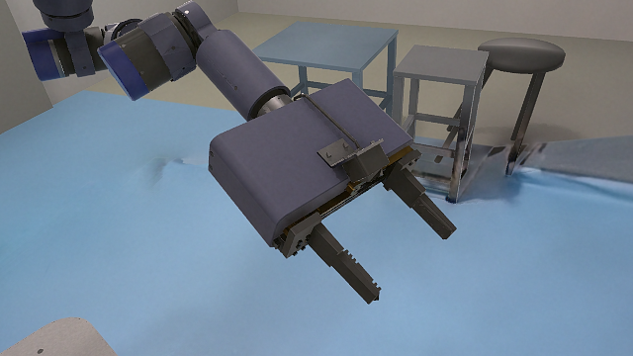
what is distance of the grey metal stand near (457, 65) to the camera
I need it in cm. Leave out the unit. 158.5
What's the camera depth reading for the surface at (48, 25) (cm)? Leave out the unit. 61.1
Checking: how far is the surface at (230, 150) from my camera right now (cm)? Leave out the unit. 32.7
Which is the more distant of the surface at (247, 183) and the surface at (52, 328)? surface at (52, 328)
